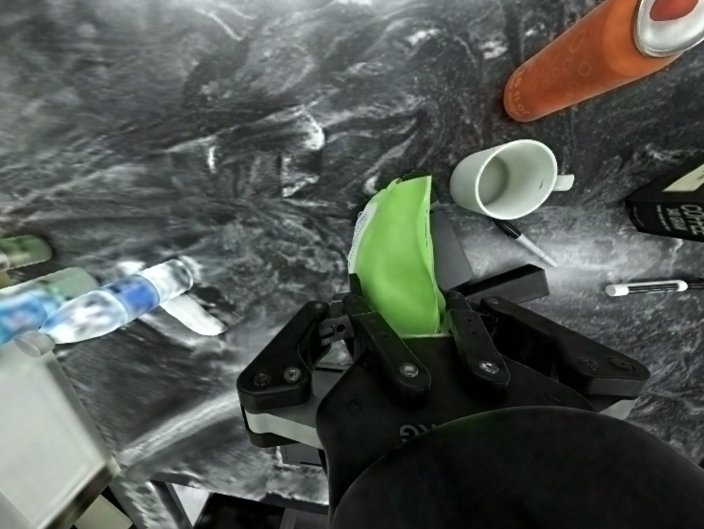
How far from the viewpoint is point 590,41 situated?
17.9 centimetres

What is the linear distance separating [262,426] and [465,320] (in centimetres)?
8.7

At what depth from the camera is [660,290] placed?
352 millimetres

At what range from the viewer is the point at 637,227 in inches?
13.38

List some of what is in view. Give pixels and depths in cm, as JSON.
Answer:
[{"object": "white mug", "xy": [496, 194], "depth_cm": 33.4}, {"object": "water bottle", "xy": [87, 307], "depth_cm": 29.4}, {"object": "small bottle", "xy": [30, 254], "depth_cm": 41.7}, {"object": "black white marker", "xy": [644, 286], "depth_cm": 35.4}, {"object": "orange can", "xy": [576, 56], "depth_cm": 19.1}]

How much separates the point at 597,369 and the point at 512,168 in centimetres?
31.1

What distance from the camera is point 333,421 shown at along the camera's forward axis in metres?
0.061

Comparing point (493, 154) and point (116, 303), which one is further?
point (116, 303)

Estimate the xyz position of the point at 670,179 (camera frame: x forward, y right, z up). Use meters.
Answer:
(0.295, 0.402, 0.107)

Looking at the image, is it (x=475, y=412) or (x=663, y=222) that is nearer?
(x=475, y=412)

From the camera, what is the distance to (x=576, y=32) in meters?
0.192

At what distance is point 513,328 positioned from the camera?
11.4 cm

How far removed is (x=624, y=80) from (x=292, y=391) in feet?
1.037

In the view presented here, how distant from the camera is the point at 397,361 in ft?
0.237

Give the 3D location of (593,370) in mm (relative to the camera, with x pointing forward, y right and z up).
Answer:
(75, 80, -35)

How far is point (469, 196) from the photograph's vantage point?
27.3cm

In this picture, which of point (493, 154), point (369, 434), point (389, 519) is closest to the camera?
point (389, 519)

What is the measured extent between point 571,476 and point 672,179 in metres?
0.479
